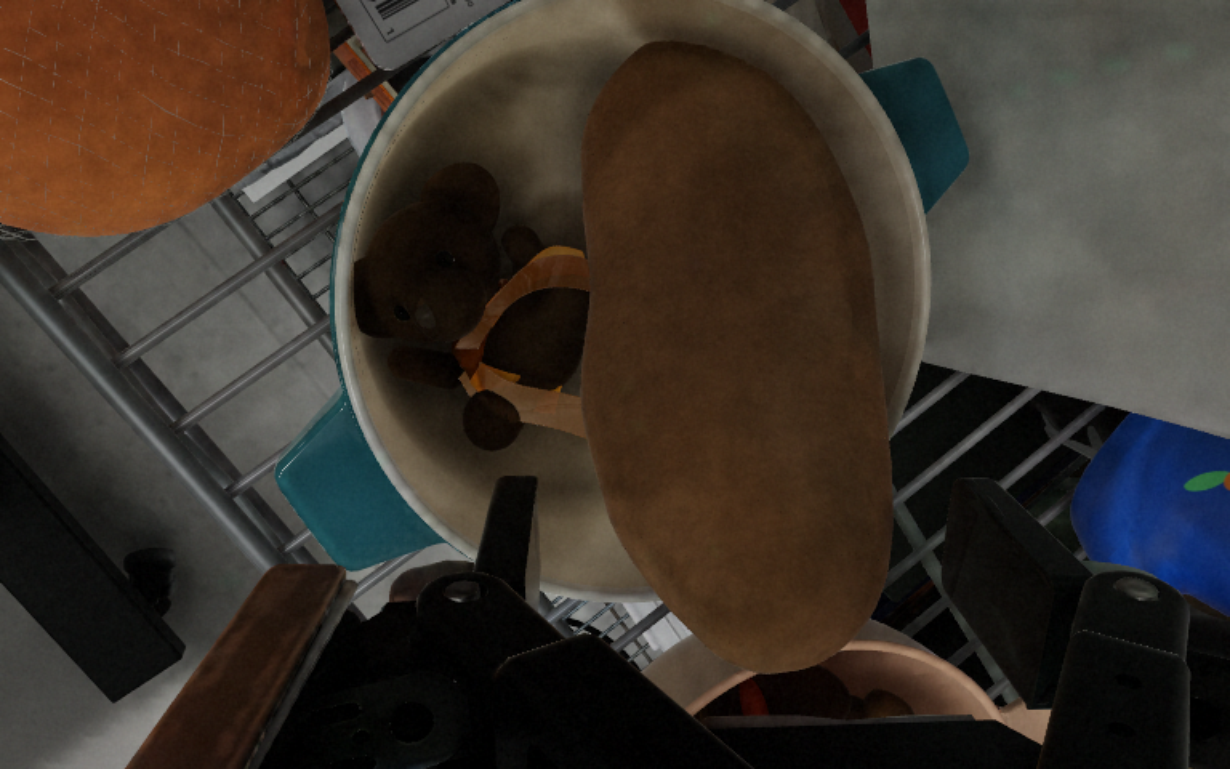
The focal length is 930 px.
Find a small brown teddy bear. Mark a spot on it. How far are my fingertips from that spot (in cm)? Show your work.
Where the fingertips would meet: pixel (735, 509), depth ≈ 17.4 cm
Small brown teddy bear: pixel (441, 261), depth ≈ 20.2 cm
Ahead = object depth - fingertip depth = 20.2 - 17.4 = 2.8 cm
Right of the fingertips ≈ -6.0 cm
Down from the fingertips ≈ -5.0 cm
Total distance = √(ahead² + right² + down²) = √(2.8² + (-6.0)² + (-5.0)²) = 8.3 cm
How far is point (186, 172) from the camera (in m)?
0.172
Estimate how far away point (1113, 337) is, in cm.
19.7
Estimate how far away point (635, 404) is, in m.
0.181
